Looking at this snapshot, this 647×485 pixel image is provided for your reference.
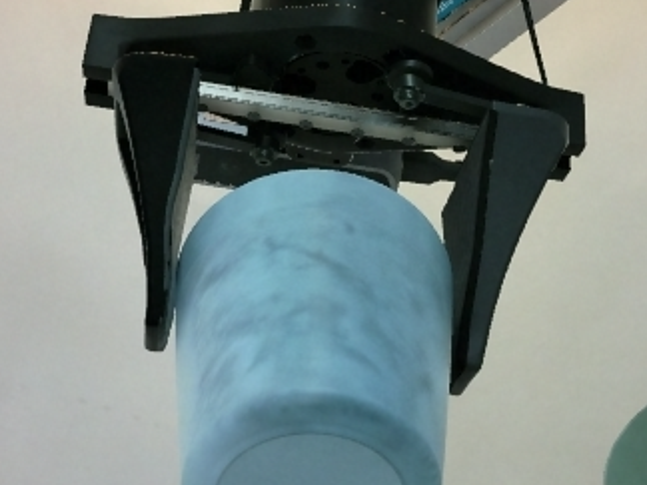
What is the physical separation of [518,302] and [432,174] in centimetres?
41.6

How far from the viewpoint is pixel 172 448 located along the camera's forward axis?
0.753 m

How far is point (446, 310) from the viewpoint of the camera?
0.285m

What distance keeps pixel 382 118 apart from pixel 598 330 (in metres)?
0.438

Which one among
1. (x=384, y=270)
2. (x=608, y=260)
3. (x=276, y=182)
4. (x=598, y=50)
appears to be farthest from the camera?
(x=598, y=50)

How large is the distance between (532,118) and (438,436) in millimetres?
100

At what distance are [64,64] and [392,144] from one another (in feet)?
1.934

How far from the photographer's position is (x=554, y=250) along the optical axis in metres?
0.821

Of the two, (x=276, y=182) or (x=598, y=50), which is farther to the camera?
(x=598, y=50)

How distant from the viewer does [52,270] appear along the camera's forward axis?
0.758m

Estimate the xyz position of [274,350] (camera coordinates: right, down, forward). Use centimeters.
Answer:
(-1.0, 2.3, 24.2)

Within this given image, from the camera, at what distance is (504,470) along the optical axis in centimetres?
70.2

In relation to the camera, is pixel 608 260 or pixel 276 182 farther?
pixel 608 260

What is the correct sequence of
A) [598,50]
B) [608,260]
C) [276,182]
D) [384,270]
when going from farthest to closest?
[598,50]
[608,260]
[276,182]
[384,270]

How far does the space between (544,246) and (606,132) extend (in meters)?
0.110

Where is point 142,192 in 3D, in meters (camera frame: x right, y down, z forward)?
(-0.046, -0.013, 0.291)

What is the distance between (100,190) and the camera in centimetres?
83.9

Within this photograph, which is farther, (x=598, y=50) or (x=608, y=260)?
(x=598, y=50)

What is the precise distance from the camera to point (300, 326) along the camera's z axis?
0.807ft

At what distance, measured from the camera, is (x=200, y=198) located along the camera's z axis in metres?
0.927

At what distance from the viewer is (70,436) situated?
0.694m

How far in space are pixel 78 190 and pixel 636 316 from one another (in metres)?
0.396

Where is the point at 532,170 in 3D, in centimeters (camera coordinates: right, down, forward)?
(5.6, -1.9, 30.4)
